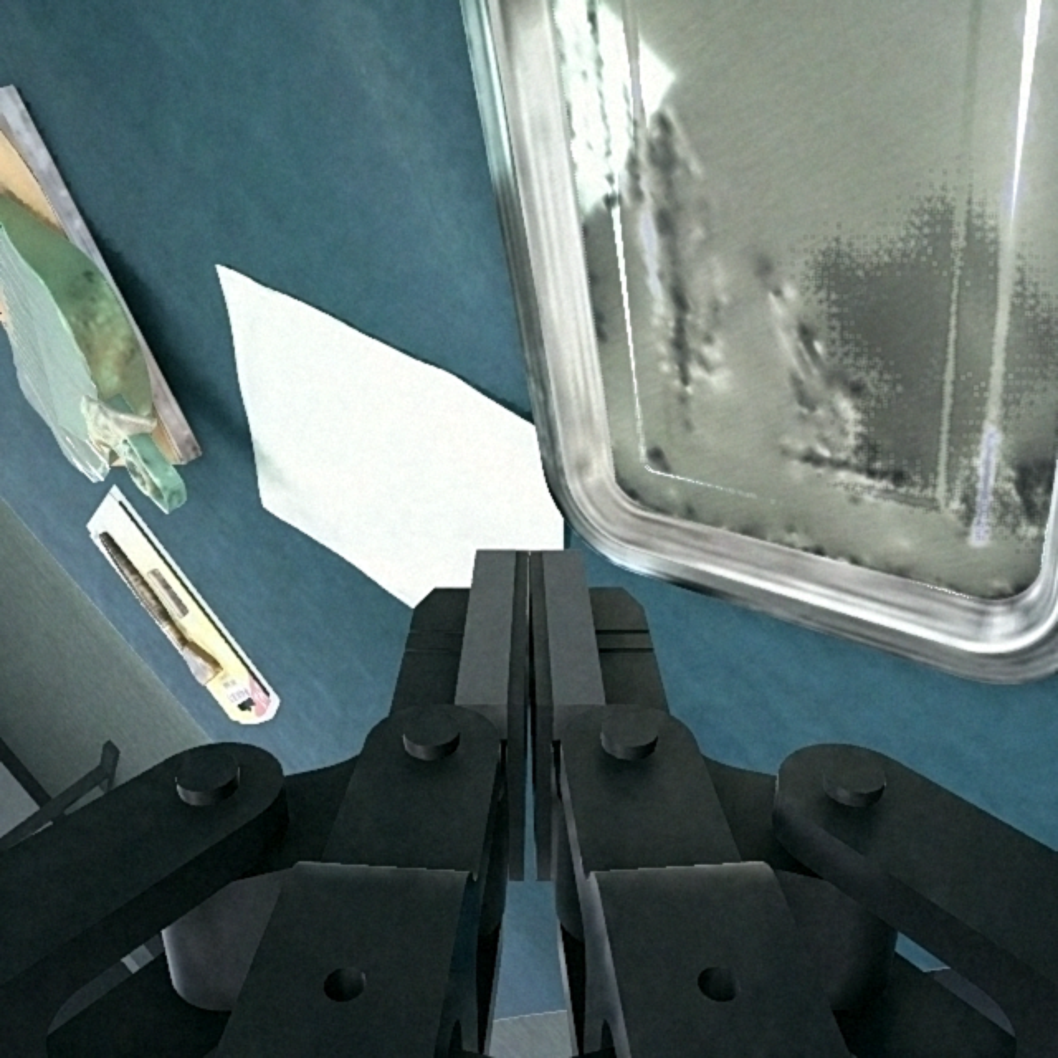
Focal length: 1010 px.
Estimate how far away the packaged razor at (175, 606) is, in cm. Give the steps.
Actual size ≈ 19.4 cm
Edges: (99, 507), (262, 720)
Size in pixels = √((262 − 99)² + (720 − 507)²) = 268 px
Depth = focal length × actual size / size in pixels = 1010 × 19.4 / 268 = 73.1 cm
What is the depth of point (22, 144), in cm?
50.6
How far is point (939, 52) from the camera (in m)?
0.23
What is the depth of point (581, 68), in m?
0.29
